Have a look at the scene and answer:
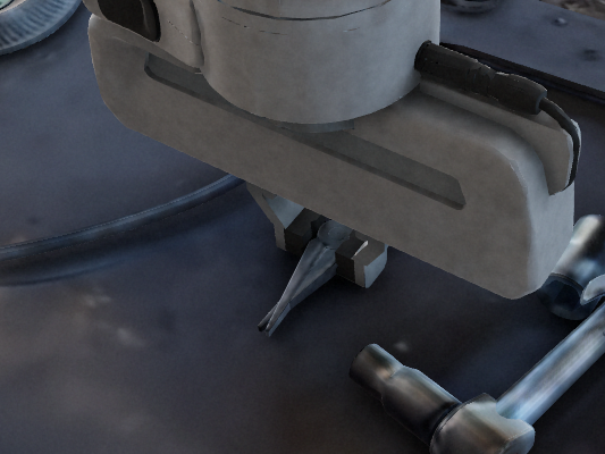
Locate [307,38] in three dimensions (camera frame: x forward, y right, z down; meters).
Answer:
(0.422, 0.001, -0.060)

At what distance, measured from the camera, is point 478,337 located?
0.537 meters

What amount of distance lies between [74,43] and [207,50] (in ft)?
0.806

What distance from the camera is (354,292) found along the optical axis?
1.827 feet

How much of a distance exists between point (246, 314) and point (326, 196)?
7.2 centimetres

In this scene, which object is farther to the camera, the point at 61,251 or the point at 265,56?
the point at 61,251

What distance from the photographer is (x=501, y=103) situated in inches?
17.28

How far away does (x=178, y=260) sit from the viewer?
22.62 inches

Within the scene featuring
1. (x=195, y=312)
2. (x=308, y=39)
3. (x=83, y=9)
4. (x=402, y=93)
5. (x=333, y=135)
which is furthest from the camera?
(x=83, y=9)

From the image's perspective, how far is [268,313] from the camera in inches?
21.40

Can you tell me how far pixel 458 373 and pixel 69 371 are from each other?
0.156m

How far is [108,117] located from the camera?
64.0 cm

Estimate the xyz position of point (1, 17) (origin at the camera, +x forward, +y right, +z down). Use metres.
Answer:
(0.676, -0.153, -0.106)

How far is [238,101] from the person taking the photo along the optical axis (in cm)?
45.5

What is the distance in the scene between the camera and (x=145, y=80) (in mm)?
527

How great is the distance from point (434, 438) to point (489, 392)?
1.77 inches
